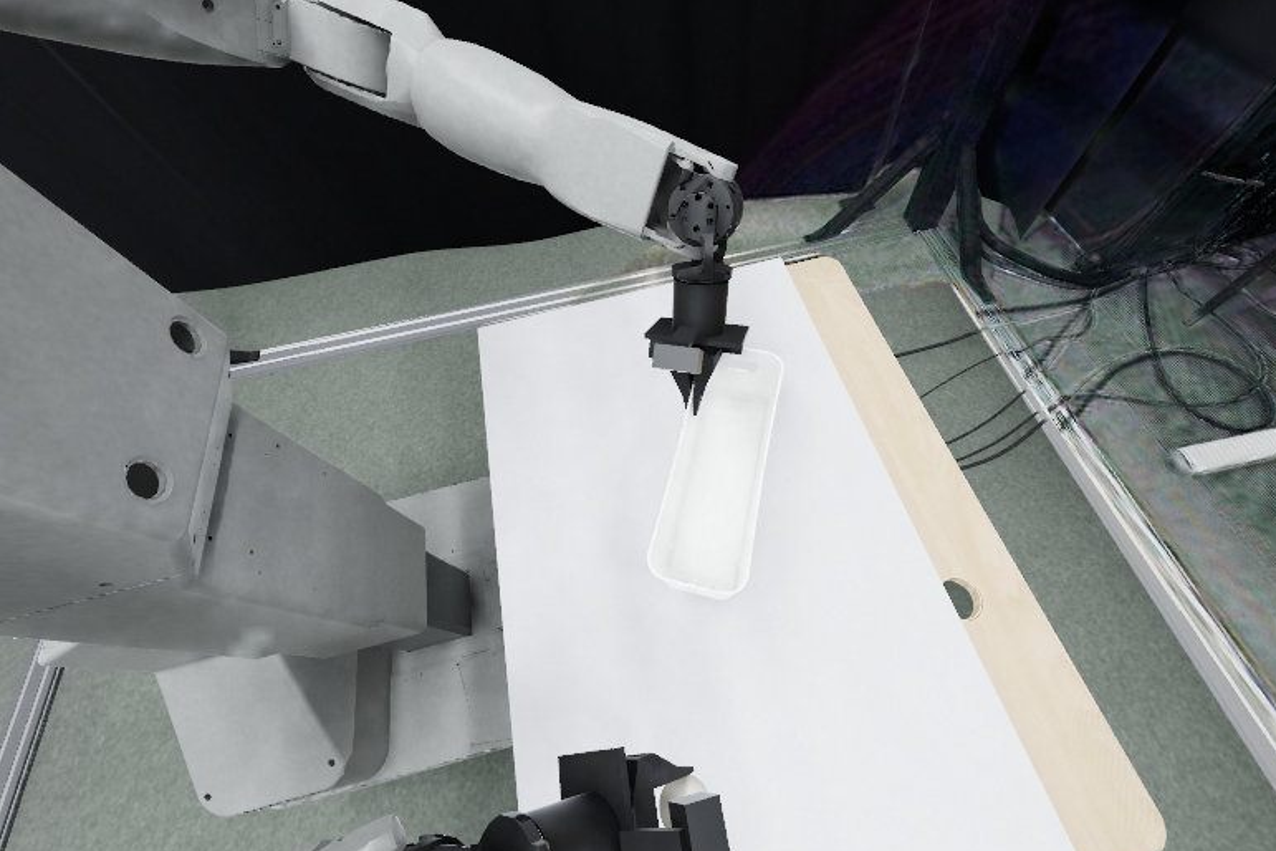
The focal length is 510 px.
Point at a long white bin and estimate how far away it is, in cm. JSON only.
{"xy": [730, 411], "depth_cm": 66.2}
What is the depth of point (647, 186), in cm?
47.4
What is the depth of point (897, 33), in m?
1.378
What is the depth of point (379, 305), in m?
1.701
